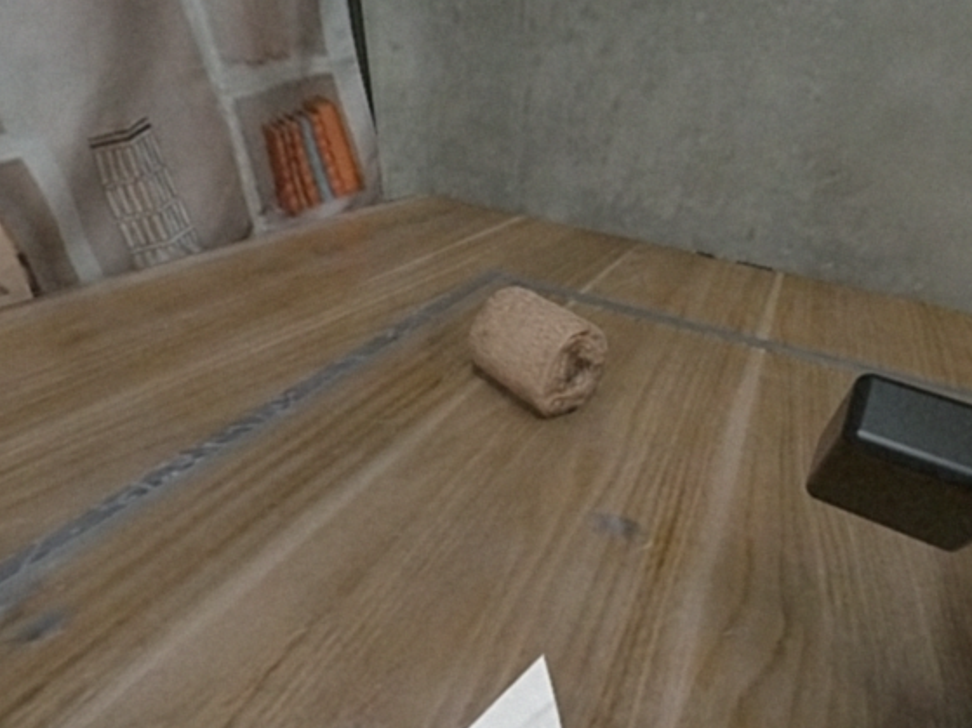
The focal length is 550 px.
[request] What's the minimum gripper opening that fits around the brown cylinder @ 515,343? (in centimeters)
[reply] 6.1
[request] Quick one: depth of the brown cylinder @ 515,343? (in centimeters)
[reply] 33.9
[request] What's the overall length of the brown cylinder @ 515,343? (in centimeters)
[reply] 9.1
